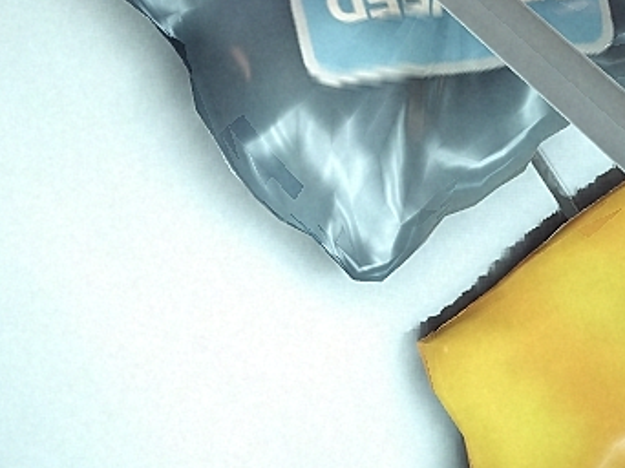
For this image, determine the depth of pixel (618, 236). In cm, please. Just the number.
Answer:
23.3
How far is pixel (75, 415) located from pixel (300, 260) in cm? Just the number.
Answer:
5.1
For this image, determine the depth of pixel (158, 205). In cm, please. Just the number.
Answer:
22.7
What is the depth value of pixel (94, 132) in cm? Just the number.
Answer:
22.7
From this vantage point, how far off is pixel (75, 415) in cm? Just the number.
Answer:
21.9
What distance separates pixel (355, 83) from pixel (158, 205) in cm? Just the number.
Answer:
4.4
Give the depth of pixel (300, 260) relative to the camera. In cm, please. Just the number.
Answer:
23.1
